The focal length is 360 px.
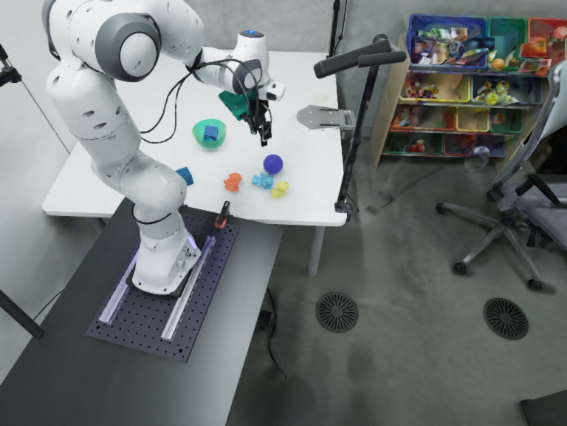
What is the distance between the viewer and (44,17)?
59.4cm

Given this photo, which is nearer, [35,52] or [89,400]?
[89,400]

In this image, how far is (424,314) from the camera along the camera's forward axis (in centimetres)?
181.6

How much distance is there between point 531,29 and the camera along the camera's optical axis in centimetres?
191.6

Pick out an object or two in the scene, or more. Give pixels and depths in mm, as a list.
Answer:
- light blue toy [268, 180]: 1458 mm
- chair [554, 205]: 1689 mm
- grey metal plate [313, 117]: 1718 mm
- green bowl [221, 135]: 1634 mm

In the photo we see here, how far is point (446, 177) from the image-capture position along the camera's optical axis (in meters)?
2.370

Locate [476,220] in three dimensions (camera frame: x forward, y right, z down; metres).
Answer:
(2.168, 1.174, 0.047)

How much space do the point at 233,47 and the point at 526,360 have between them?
7.372 feet

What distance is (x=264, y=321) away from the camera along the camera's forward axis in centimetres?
167.7

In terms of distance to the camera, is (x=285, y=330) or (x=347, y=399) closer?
(x=347, y=399)

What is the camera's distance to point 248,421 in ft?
5.020

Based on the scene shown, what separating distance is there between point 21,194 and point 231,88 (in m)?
0.946

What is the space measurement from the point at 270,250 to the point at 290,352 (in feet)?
2.470

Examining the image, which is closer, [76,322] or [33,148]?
[76,322]

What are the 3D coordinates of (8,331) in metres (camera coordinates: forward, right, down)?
(1.274, -0.982, 0.423)

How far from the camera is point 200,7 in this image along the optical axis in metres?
1.930

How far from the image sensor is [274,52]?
2095mm

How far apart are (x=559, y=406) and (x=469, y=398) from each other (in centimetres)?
33.6
